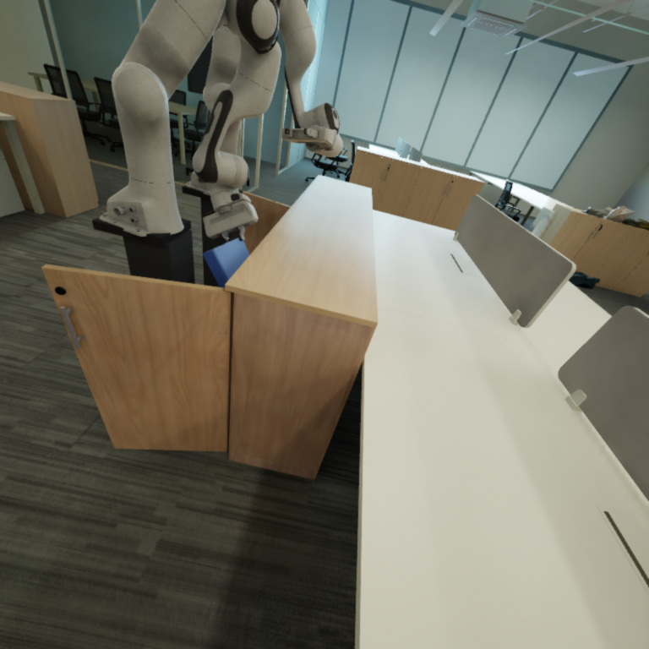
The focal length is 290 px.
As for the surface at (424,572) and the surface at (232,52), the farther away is the surface at (232,52).
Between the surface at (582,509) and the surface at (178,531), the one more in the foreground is the surface at (582,509).
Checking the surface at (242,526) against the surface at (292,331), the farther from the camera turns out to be the surface at (242,526).
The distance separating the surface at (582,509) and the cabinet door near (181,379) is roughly 1109mm.
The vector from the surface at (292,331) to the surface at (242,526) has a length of 825mm.
